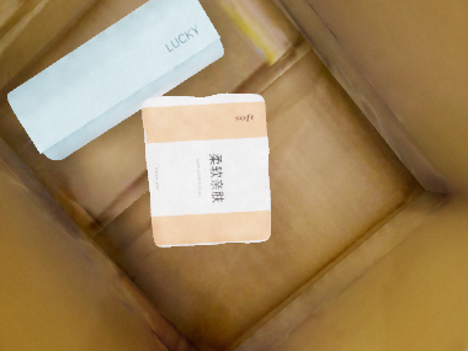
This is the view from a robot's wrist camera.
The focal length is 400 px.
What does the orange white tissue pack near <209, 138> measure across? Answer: 8.7 cm
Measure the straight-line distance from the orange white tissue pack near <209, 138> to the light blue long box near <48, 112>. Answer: 11.9 cm
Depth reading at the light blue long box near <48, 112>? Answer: 29.2 cm
